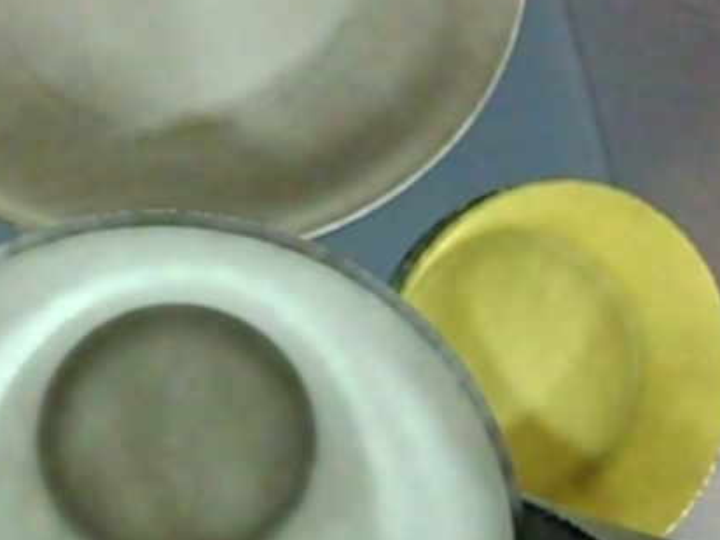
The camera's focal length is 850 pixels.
I'd like the distance from the camera to the spot at 137,399. Measure in cm.

~15.5 cm

I'd like the distance from the camera to the cream white cup located at 158,519. Measure in cm.

~15.6 cm

I'd like the distance from the camera to the spot at 112,81. Measure in cm.

~25.1 cm

I'd like the distance from the camera to the spot at 30,91. Measure in cm.

~24.5 cm

I'd like the distance from the camera to the spot at 488,423. Measure in cm.

~8.3 cm

I'd like the distance from the camera to the spot at 530,327. Measure in cm.

~28.5 cm

